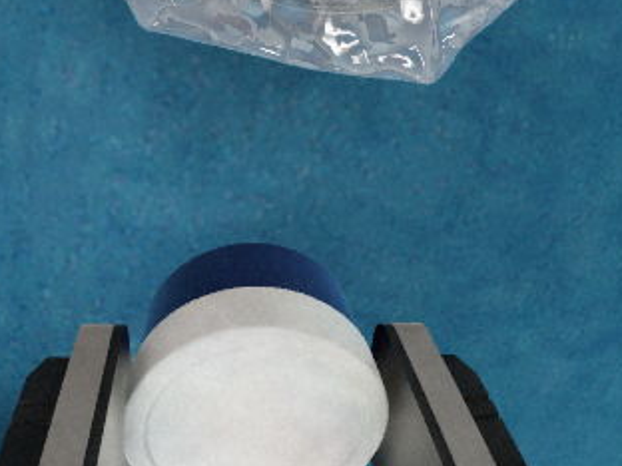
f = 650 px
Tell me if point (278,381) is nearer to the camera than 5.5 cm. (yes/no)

No.

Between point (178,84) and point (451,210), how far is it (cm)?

7.7 cm.

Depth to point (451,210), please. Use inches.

6.7 in.

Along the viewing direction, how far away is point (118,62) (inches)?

5.6 in.

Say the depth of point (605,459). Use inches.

8.8 in.

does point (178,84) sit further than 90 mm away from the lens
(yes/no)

Yes.

